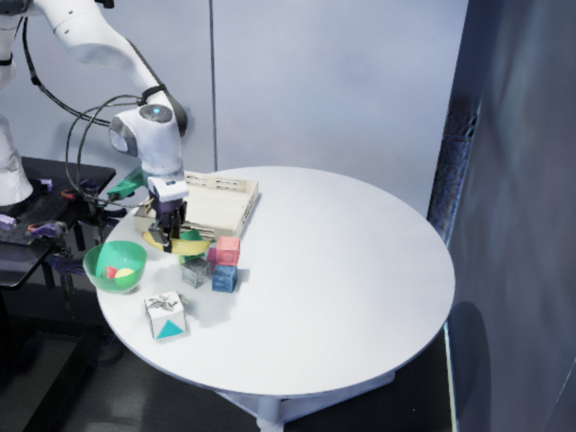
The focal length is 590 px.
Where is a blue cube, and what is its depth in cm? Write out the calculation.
Pixel: (228, 281)
Edges: (224, 265), (224, 291)
Apparent size = 291 - 265 = 26 px
Actual size ≈ 6.8 cm
Distance = focal length · actual size / apparent size = 590 · 6.8 / 26 = 154.3 cm
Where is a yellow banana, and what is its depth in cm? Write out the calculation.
Pixel: (191, 247)
Edges: (172, 246), (208, 247)
Apparent size = √((208 - 172)² + (247 - 246)²) = 36 px
Actual size ≈ 8.5 cm
Distance = focal length · actual size / apparent size = 590 · 8.5 / 36 = 139.3 cm
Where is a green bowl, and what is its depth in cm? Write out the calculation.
Pixel: (126, 258)
Edges: (83, 267), (145, 267)
Apparent size = 145 - 83 = 62 px
Actual size ≈ 15.3 cm
Distance = focal length · actual size / apparent size = 590 · 15.3 / 62 = 145.6 cm
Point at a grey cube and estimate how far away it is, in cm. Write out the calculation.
Pixel: (190, 273)
Edges: (195, 258), (195, 288)
Apparent size = 288 - 258 = 30 px
Actual size ≈ 7.8 cm
Distance = focal length · actual size / apparent size = 590 · 7.8 / 30 = 153.4 cm
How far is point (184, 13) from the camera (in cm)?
232.0
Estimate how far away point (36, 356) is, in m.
2.237
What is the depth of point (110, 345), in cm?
224.1
